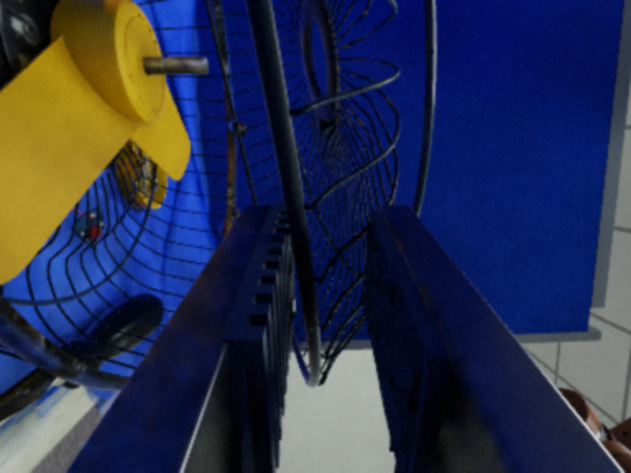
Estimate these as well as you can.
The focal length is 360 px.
Can you see whether the spot at (602,212) or the spot at (35,50) is farther from the camera?
spot at (602,212)
Where along the depth axis is the spot at (171,332), counting from the camera? [inches] Digits only.
1.4
Range to the spot at (125,115)? [inches] Digits only.
6.5
distance from camera to the spot at (30,143)? [inches] Digits only.
4.8
From the camera, how far is the spot at (201,406)? [inches] Digits only.
1.1
the depth at the spot at (53,35)? [inches] Digits only.
5.7
how far away is the spot at (30,143) from the spot at (171,332)
[inches] Digits only.
4.9
how far between the spot at (602,212) and the spot at (35,50)
[inches] Digits only.
23.8
